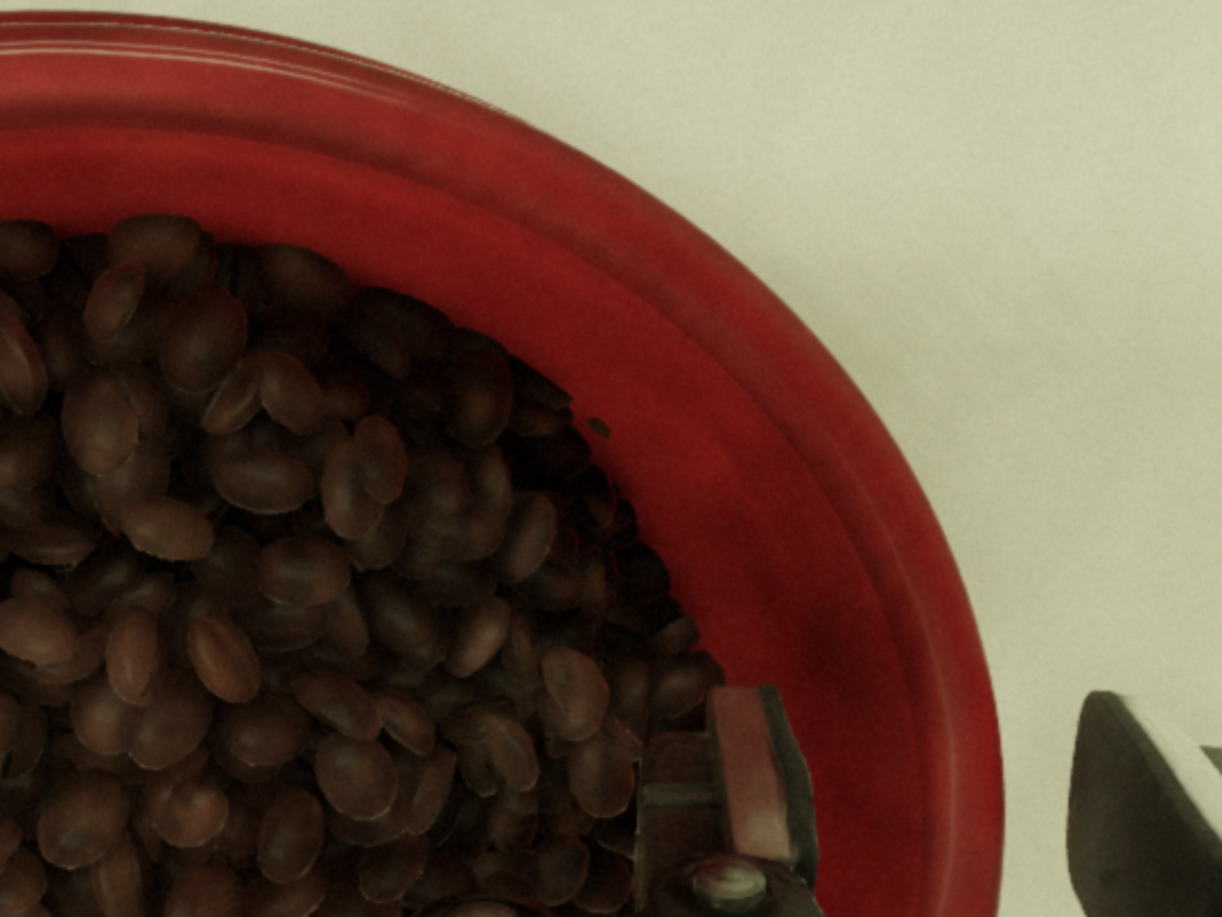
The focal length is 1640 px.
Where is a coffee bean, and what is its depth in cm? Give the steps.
Location: (202, 339)
Opposite edges: (184, 390), (224, 291)
Size in pixels = sqrt((224 - 184)^2 + (390 - 291)^2) = 107 px
True size ≈ 1.0 cm
Distance = focal length * true size / size in pixels = 1640 * 1.0 / 107 = 15.3 cm
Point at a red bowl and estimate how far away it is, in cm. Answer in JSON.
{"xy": [834, 552], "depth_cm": 15.4}
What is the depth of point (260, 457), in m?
0.157
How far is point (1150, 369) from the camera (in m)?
0.229
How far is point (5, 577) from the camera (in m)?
0.167
